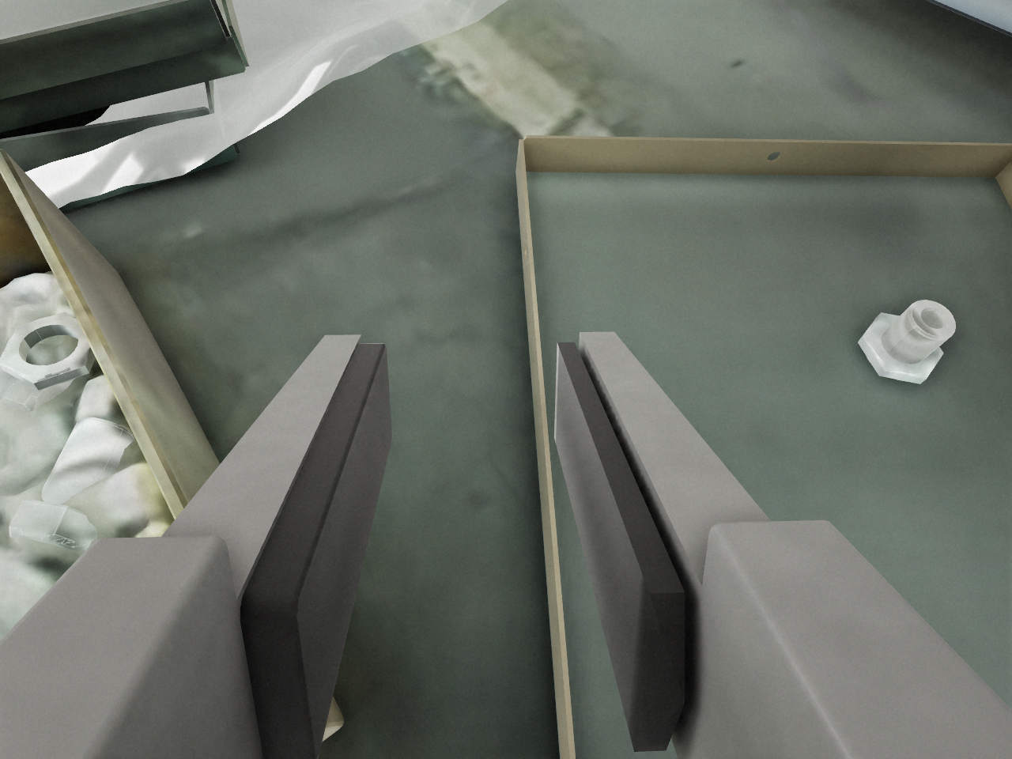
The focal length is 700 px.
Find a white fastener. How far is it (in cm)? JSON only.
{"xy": [920, 338], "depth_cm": 16.0}
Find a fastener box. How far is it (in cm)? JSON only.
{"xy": [161, 434], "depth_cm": 12.5}
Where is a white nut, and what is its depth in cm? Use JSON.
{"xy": [37, 379], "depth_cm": 14.4}
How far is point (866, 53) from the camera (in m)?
0.244
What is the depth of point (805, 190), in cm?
20.1
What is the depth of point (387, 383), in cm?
8.0
